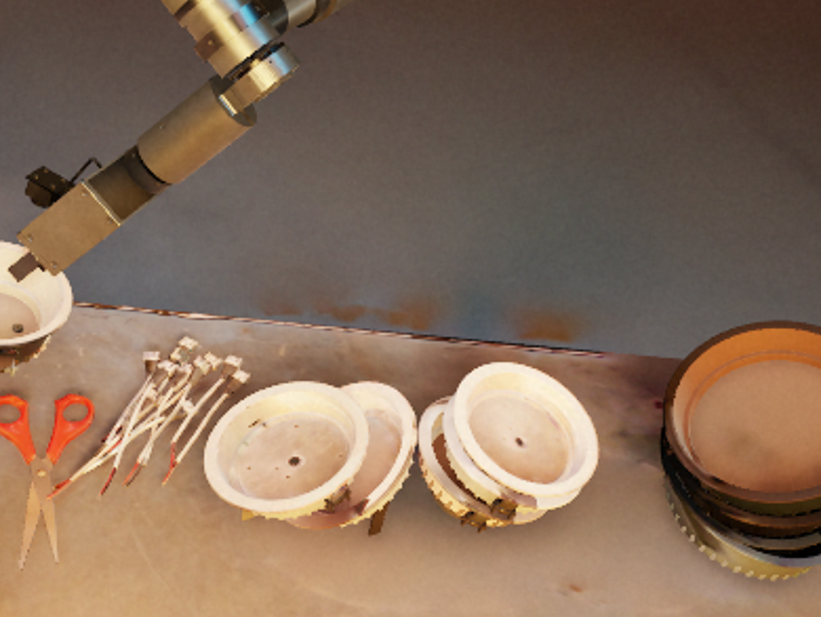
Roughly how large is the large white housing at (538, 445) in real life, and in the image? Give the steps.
True span ≈ 14.5 cm
Edge pixels: (468, 374), (580, 487)
Span in pixels = √((580 - 468)² + (487 - 374)²) = 159 px
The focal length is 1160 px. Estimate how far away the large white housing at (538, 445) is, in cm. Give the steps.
Distance from the camera = focal length · true span / span in pixels = 1160 · 14.5 / 159 = 105.8 cm
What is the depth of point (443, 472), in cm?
104.0
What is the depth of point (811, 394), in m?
1.126
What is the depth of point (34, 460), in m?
1.004
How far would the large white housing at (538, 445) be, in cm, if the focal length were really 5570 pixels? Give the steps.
Distance from the camera = focal length · true span / span in pixels = 5570 · 14.5 / 159 = 508.0 cm
